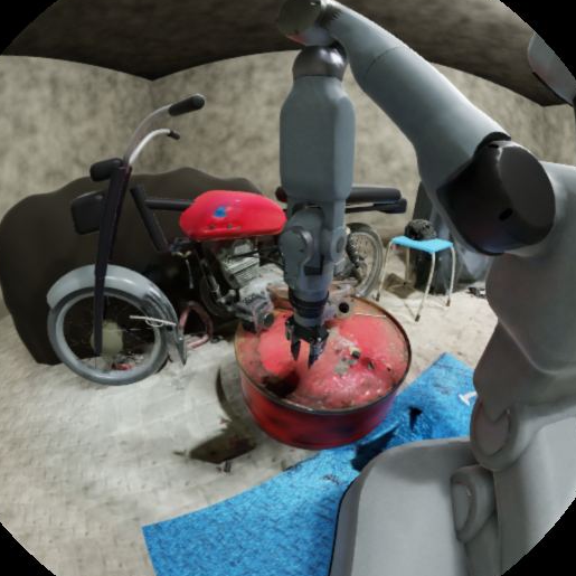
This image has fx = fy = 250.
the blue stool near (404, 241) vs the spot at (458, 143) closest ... The spot at (458, 143).
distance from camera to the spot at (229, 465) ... 61.7 centimetres.
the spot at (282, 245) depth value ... 36.8 centimetres.
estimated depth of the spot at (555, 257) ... 14.6 centimetres.
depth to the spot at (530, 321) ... 18.3 centimetres.
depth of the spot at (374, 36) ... 16.4 centimetres.
